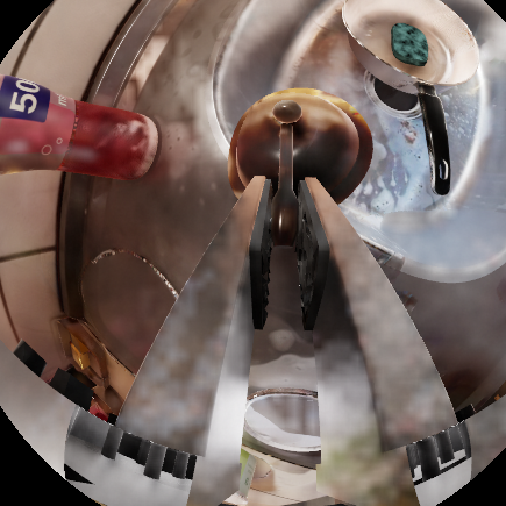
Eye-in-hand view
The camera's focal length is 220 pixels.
Along the gripper's pointing direction, how far is the fingertip plane from the green sponge, in m? That'd be 0.211 m.
Where's the green sponge relative to the claw, left or right? Going by the photo, right.
How should I move, left or right, to get my gripper in line with the red dish soap bottle at <64, 123>? It's left for the red dish soap bottle at <64, 123>.
how far should the hand go to the side and up or down to be in front of the saucepan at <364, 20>
Report lengths in m. 0.128 m right and 0.219 m up, then it's aligned.
on the wrist cam picture how far up or down is the red dish soap bottle at <64, 123> from where the fingers aim
Report lengths in m. Nudge it 0.051 m up.
By how much should the gripper move forward to bring its tips level with the saucepan, in m? Approximately 0.266 m.
